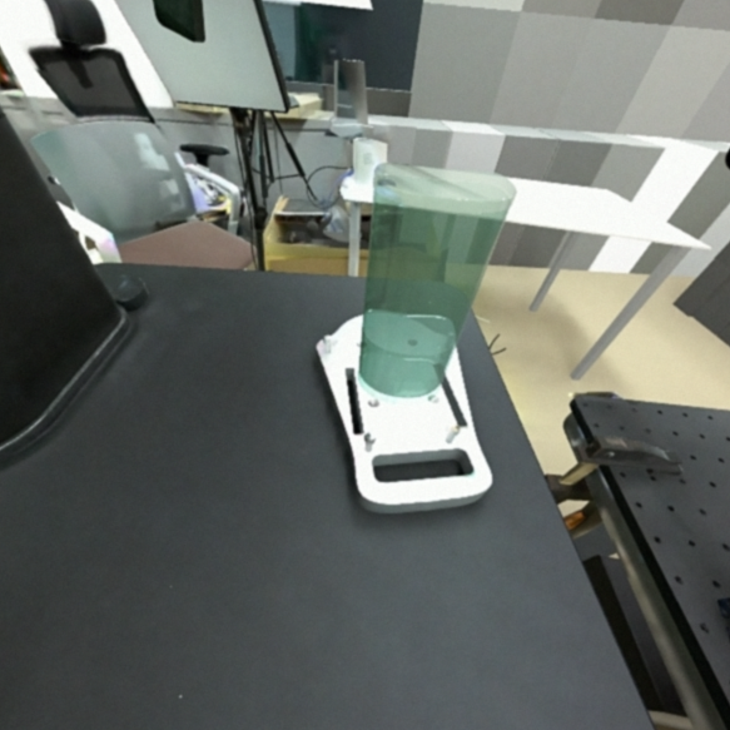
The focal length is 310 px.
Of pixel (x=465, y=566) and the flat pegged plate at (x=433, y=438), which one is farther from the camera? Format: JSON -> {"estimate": "flat pegged plate at (x=433, y=438)"}
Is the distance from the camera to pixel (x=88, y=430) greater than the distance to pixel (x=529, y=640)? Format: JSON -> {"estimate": true}
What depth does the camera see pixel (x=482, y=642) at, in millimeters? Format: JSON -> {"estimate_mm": 219}
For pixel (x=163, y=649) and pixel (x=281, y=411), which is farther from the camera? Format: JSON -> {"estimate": "pixel (x=281, y=411)"}
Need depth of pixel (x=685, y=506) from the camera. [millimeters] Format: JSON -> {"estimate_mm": 296}
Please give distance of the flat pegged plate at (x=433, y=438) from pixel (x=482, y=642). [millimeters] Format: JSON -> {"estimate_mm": 158}
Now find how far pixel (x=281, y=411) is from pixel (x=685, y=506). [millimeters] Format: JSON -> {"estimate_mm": 413}
